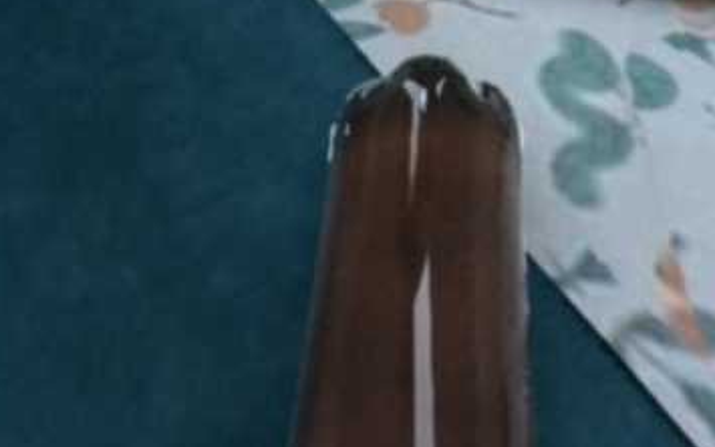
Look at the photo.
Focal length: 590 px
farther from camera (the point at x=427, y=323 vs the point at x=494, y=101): point at x=494, y=101
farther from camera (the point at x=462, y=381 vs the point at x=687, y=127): point at x=687, y=127
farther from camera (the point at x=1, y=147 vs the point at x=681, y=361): point at x=1, y=147
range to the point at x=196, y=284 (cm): 20.1
